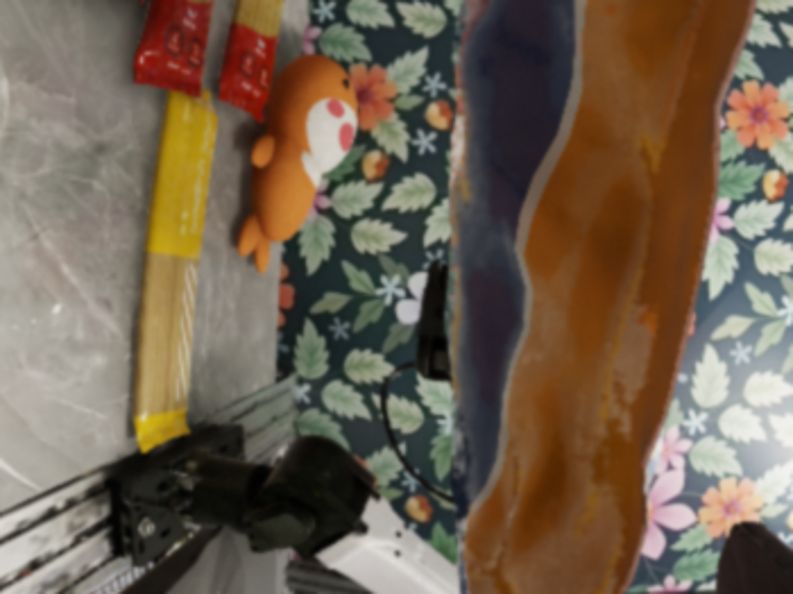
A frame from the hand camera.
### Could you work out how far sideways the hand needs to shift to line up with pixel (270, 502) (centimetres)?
15.7 centimetres to the left

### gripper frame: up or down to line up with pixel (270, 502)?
down

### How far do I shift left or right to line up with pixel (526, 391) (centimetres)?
0.6 centimetres to the right

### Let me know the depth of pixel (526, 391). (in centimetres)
8.7 centimetres

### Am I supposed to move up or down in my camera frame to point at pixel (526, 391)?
up

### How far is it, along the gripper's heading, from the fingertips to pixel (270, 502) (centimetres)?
26.9 centimetres

